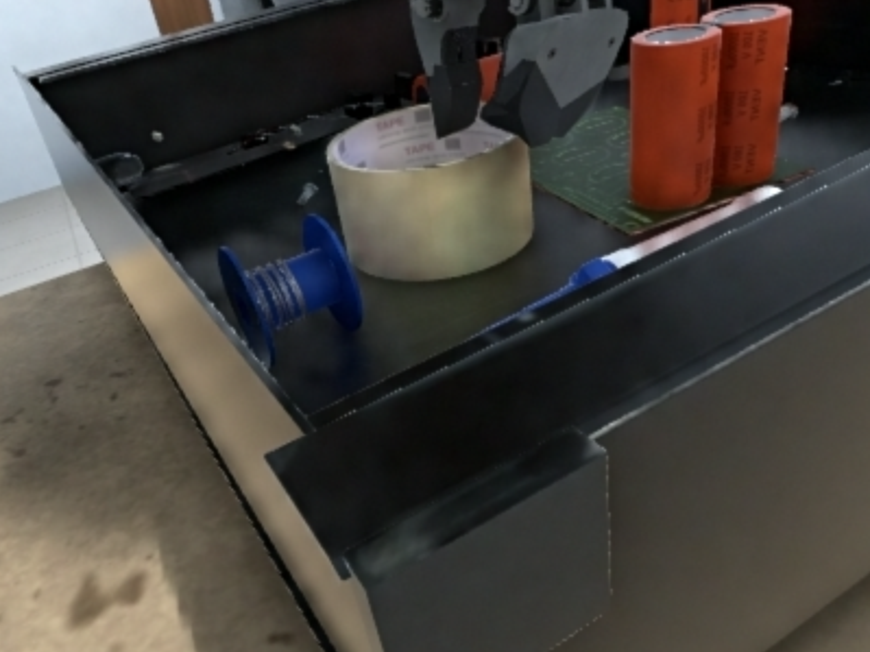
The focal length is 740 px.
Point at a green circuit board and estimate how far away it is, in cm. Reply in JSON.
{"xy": [679, 94], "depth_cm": 30.4}
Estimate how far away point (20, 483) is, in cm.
25.9
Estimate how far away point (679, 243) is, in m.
0.136
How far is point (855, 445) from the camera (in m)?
0.136
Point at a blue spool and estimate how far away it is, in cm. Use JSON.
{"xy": [258, 310], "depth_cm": 25.5}
